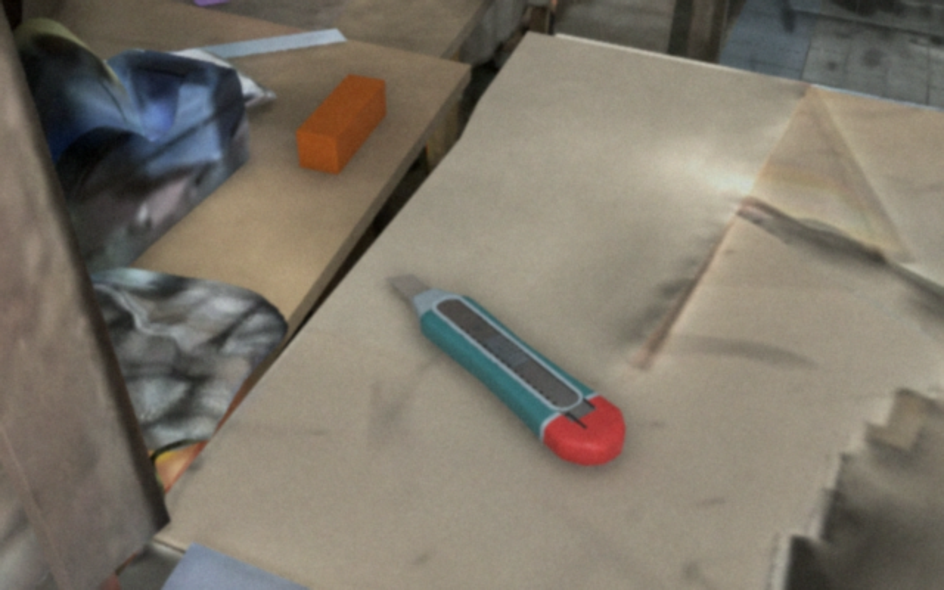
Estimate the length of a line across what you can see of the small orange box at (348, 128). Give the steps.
Real size ≈ 4.1 cm
Endpoints: (320, 105), (364, 141)
Size in pixels = √((364 − 320)² + (141 − 105)²) = 57 px
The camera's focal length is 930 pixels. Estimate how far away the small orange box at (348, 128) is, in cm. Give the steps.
Distance from the camera = focal length × real size / size in pixels = 930 × 4.1 / 57 = 66.9 cm
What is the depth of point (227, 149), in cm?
63.7
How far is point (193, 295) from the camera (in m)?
0.498
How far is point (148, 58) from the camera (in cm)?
61.8
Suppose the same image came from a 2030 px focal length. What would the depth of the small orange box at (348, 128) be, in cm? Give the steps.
Distance from the camera = focal length × real size / size in pixels = 2030 × 4.1 / 57 = 146.0 cm
